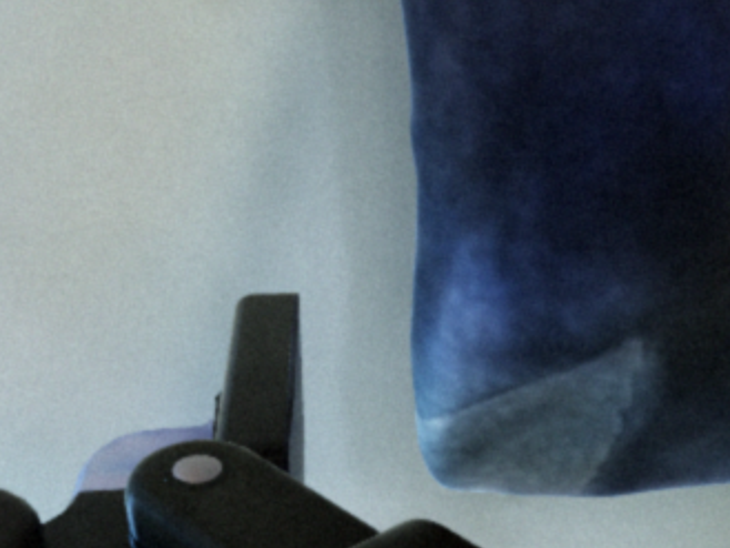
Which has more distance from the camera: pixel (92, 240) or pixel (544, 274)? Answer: Pixel (92, 240)
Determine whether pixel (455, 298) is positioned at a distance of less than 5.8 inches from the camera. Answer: No
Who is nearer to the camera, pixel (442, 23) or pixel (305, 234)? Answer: Pixel (442, 23)
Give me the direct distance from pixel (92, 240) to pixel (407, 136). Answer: 2.8 inches
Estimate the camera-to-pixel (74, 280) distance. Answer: 11.7 inches
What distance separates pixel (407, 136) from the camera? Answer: 10.9 inches
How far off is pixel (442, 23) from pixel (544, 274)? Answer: 1.9 inches
